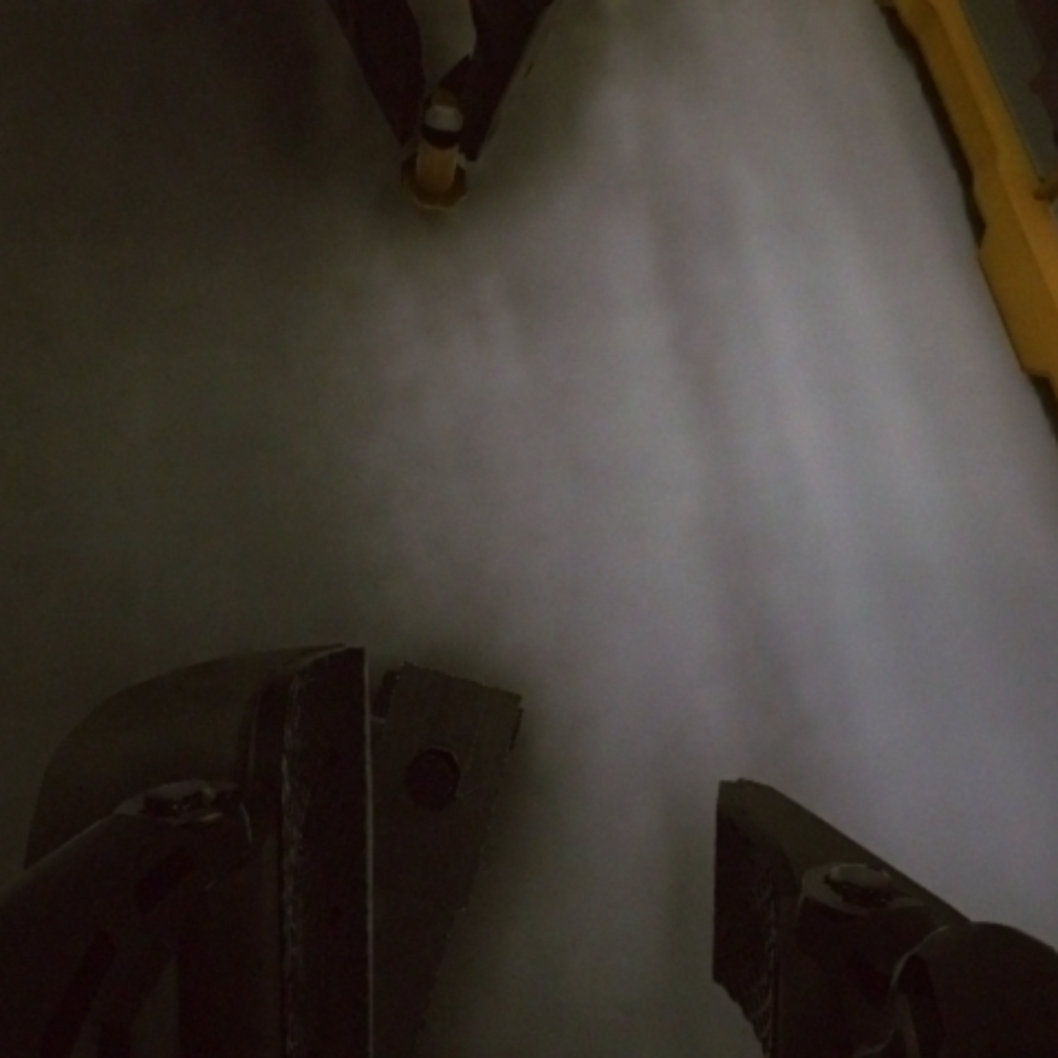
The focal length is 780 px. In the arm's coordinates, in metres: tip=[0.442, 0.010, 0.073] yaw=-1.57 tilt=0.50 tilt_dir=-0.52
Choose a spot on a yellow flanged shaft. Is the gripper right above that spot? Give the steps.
Yellow flanged shaft: pixel (435, 173)
Spot straight below the gripper: (478, 834)
Gap right in the picture: about -0.023 m
Gap up in the picture: about 0.163 m
Picture right, in the arm's axes = (cos(yaw), sin(yaw)) = (cos(-1.57), sin(-1.57)) = (0.001, -1.000)
Picture up, in the arm's axes = (-sin(yaw), cos(yaw)) = (1.000, 0.001)
Move = gap right * picture right + gap up * picture up = -0.023 * (0.001, -1.000) + 0.163 * (1.000, 0.001) = (0.163, 0.023) m
Target = tip + move = (0.442, 0.010) + (0.163, 0.023) = (0.605, 0.033) m
Distance to move = sqrt(0.163^2 + 0.023^2) = 0.165 m
Lined up (within 0.02 m)? 0.165 >= 0.02, so no
